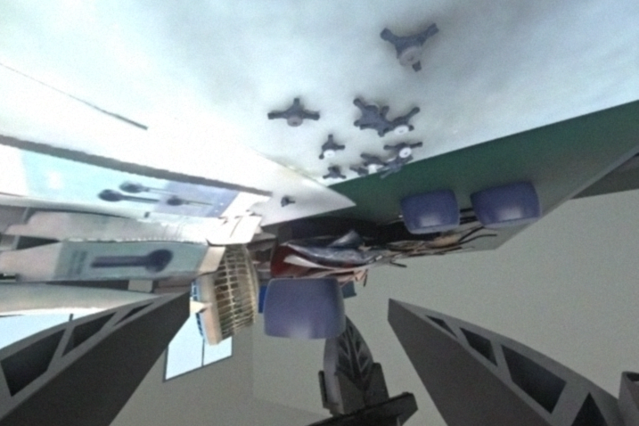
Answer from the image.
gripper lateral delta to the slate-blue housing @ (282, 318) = left: 0.009 meters
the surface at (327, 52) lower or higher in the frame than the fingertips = higher
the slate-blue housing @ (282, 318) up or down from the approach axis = down
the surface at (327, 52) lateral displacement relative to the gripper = right: 0.021 meters
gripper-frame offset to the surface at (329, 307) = right: 0.037 meters, down: 0.068 meters and forward: 0.132 meters
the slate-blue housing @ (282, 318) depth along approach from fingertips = 0.133 meters
